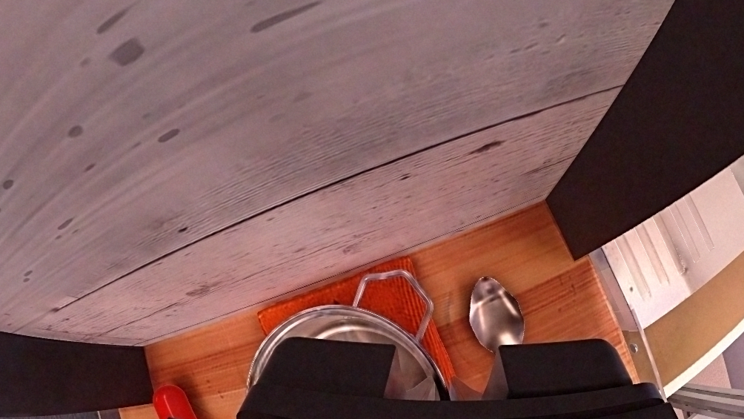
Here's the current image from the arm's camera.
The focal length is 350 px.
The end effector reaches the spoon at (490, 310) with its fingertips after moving 28 millimetres to the right, 3 millimetres up and 53 millimetres forward.
